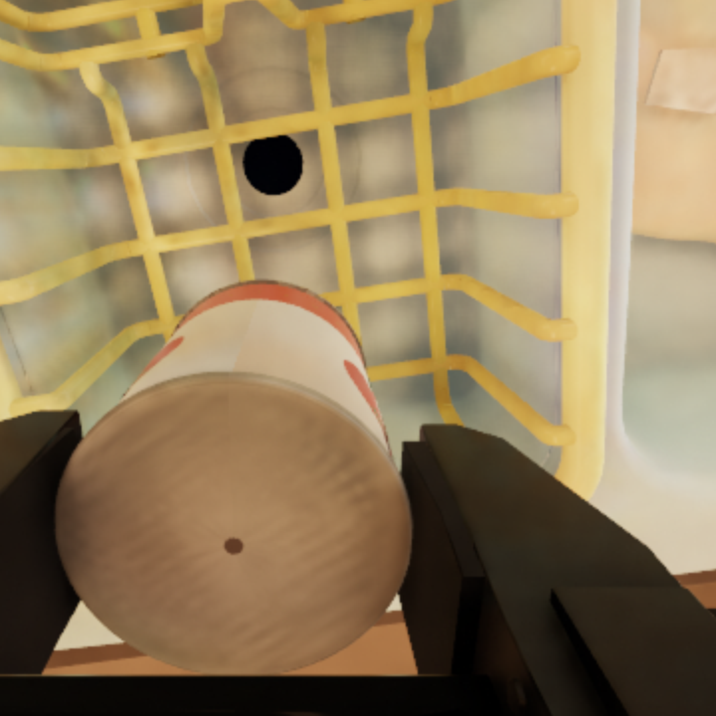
Input: is the container near 271,396 over 0.8 inches wide
Yes or no?
Output: Yes
Input: How far from the camera would you say the container near 271,396 is?
Output: 2.5 inches
